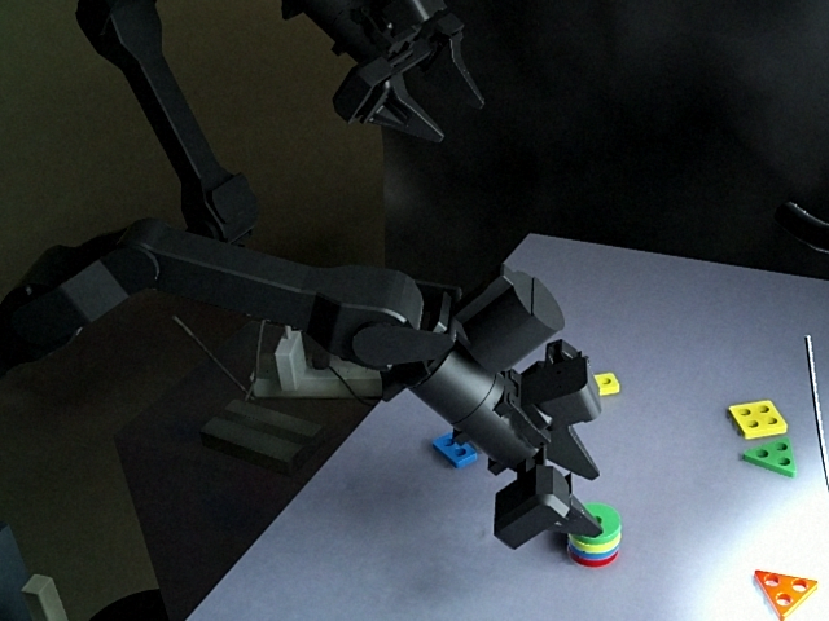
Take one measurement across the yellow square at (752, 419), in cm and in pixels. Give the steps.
True size ≈ 4.7 cm
Edge pixels: (734, 423), (780, 415)
Size in pixels = √((780 - 734)² + (423 - 415)²) = 47 px
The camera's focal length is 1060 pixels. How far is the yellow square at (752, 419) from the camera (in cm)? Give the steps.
Depth = focal length × true size / size in pixels = 1060 × 4.7 / 47 = 106.0 cm
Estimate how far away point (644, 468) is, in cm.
101.7
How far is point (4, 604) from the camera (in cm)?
101.4
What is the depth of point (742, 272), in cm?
132.6
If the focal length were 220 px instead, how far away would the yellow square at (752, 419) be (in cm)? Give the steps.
Depth = focal length × true size / size in pixels = 220 × 4.7 / 47 = 22.0 cm
